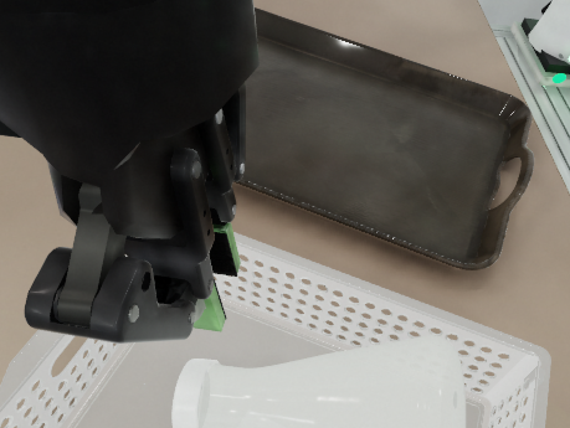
The white conical flask @ (352, 419) and the dark brown serving tray @ (370, 132) sit about thirty-seven centimetres from each other.
The dark brown serving tray @ (370, 132) is at a depth of fifty-seven centimetres.
From the viewpoint of this photo, the white conical flask @ (352, 419) is twenty-six centimetres away.
The distance from the camera to pixel (569, 132) exceeds that to pixel (209, 21) by seventy-five centimetres.
